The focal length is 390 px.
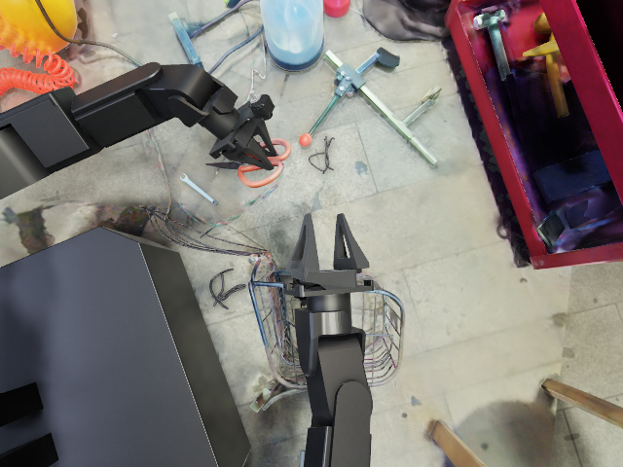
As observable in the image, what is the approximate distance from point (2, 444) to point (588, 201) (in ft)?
4.142

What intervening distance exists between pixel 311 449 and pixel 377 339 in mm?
514

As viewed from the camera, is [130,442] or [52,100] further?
[130,442]

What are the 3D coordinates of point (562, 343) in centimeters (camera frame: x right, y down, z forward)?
(59.2, 26.1, 91.8)

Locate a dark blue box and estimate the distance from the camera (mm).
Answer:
(583, 176), 848 mm

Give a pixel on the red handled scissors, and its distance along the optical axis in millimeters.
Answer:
(269, 179), 665 millimeters

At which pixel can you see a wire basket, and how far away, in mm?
(279,314), 853 mm

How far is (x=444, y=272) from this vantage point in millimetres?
952

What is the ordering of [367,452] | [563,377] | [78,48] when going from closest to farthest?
[367,452]
[563,377]
[78,48]

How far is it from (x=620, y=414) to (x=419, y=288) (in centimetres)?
42.7

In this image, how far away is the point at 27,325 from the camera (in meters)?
0.730

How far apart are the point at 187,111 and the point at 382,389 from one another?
0.735 metres

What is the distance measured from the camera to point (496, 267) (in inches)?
37.36

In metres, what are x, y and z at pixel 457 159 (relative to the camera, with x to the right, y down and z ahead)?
(0.372, -0.190, 0.993)

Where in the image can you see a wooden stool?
[612,414]

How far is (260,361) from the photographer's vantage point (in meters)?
0.935

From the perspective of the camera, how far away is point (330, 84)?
1037 millimetres

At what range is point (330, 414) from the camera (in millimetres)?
435

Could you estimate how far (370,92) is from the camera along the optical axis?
0.995 metres

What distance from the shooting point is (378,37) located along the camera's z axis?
1.049 meters

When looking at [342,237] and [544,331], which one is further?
[544,331]
